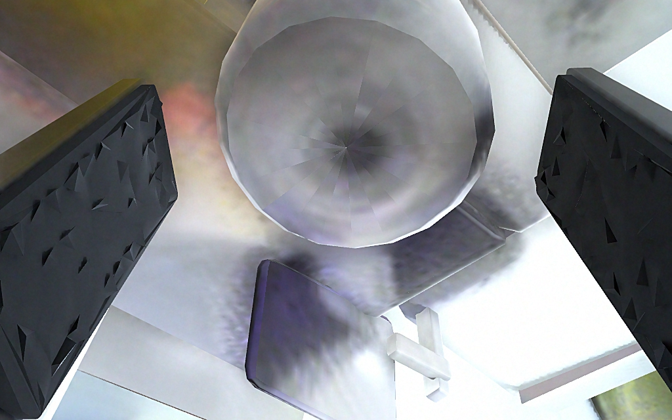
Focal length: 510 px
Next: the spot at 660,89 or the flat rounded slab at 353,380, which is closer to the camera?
The spot at 660,89
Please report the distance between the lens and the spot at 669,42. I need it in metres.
Approximately 0.101 m
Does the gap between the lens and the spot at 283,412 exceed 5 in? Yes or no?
Yes
